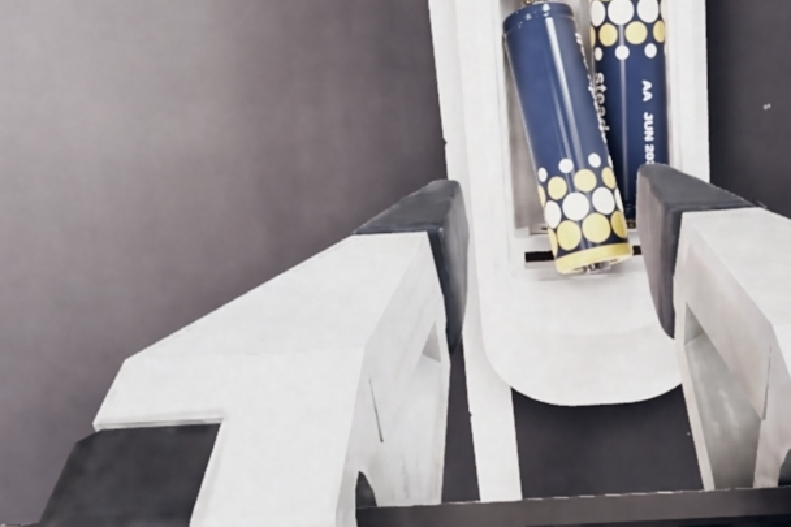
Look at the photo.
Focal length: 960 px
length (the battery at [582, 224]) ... 5 centimeters
